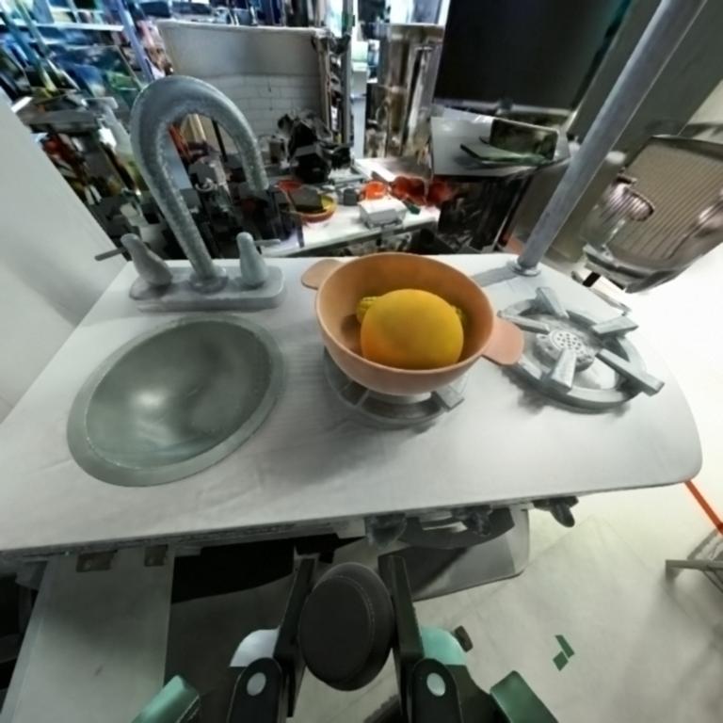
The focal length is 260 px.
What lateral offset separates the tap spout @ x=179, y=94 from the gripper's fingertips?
Left: 12.3 centimetres.
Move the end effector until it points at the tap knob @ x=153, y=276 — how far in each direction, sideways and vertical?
Left: 20.3 centimetres and up: 17.2 centimetres.
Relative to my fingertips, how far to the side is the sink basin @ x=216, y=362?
Left: 15.6 centimetres.
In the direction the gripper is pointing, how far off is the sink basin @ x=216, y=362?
17.5 centimetres.
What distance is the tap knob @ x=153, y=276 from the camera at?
25.6 centimetres.
